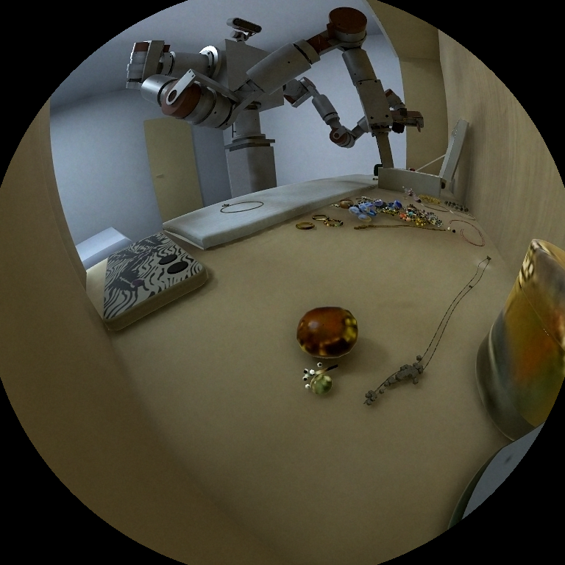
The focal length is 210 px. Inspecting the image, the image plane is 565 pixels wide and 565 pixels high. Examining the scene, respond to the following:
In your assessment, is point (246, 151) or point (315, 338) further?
point (246, 151)

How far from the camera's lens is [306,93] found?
71.2 cm

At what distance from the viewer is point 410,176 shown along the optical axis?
39.0 cm

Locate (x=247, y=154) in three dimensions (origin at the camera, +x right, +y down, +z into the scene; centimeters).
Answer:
(-12.4, -45.5, 62.2)

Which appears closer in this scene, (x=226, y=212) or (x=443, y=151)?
(x=226, y=212)

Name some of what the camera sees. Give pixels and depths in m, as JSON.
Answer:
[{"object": "dark grey necklace", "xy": [405, 374], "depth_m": 0.062}, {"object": "brown stone earring", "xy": [339, 327], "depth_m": 0.069}, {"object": "white jewelry box", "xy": [427, 185], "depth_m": 0.371}, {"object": "phone", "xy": [141, 289], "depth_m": 0.114}, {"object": "long white rectangular slab", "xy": [299, 201], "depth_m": 0.274}]

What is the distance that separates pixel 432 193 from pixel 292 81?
818 mm

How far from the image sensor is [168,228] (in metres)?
0.25

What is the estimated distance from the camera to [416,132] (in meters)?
0.73

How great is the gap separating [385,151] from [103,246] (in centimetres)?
198.4

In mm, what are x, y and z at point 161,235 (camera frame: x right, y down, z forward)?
(-147, -58, 215)

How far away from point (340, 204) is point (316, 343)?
0.25 meters

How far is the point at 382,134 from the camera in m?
0.28

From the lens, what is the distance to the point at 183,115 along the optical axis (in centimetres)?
23.7

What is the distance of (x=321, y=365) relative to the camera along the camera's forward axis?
0.229 ft

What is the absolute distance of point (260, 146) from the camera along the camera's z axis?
64.8 cm

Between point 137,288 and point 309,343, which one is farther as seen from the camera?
point 137,288

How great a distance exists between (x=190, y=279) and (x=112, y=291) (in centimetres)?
6.9
